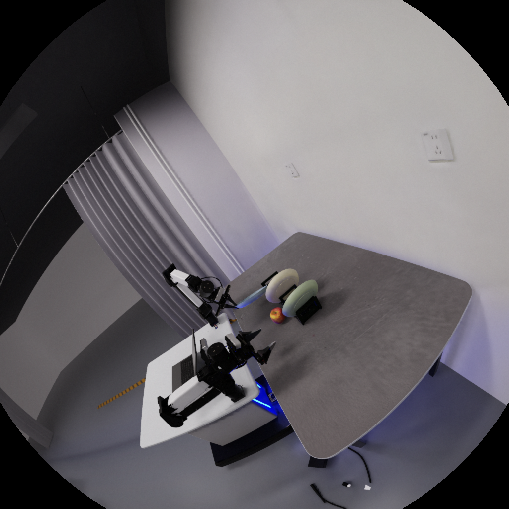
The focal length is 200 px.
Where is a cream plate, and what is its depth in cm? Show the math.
Position in the image: (292, 278)
Edges: (267, 299), (296, 271)
Apparent span = √((296 - 267)² + (299 - 271)²) = 40 px
Actual span ≈ 19.1 cm
Distance = focal length × actual span / apparent span = 200 × 19.1 / 40 = 95.5 cm
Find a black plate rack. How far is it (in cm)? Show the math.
Position in the image: (316, 305)
Edges: (297, 320), (318, 300)
Apparent span = √((318 - 297)² + (320 - 300)²) = 29 px
Actual span ≈ 12.4 cm
Distance = focal length × actual span / apparent span = 200 × 12.4 / 29 = 85.5 cm
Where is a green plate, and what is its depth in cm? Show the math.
Position in the image: (295, 299)
Edges: (283, 314), (316, 281)
Apparent span = √((316 - 283)² + (314 - 281)²) = 47 px
Actual span ≈ 18.7 cm
Distance = focal length × actual span / apparent span = 200 × 18.7 / 47 = 79.6 cm
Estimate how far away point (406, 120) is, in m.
0.359
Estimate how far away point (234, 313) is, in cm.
118.2
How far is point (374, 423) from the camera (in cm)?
33.5
